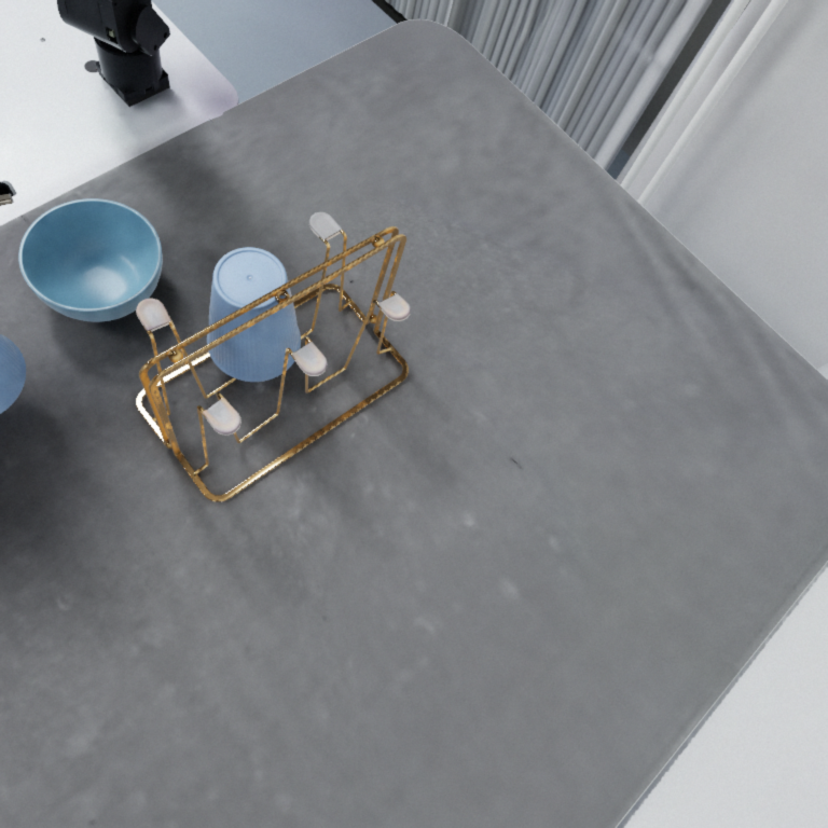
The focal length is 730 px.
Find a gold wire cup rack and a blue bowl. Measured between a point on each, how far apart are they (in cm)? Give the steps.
Gold wire cup rack: pixel (152, 308), depth ≈ 55.2 cm
Blue bowl: pixel (71, 258), depth ≈ 70.0 cm
Difference across the image ≈ 14.8 cm
Depth difference = 70.0 - 55.2 = 14.8 cm
Distance = sqrt(difference across the image^2 + depth difference^2) = sqrt(14.8^2 + 14.8^2) = 20.9 cm
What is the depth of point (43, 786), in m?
0.548
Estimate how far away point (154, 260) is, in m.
0.694
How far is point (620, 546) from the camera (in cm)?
70.3
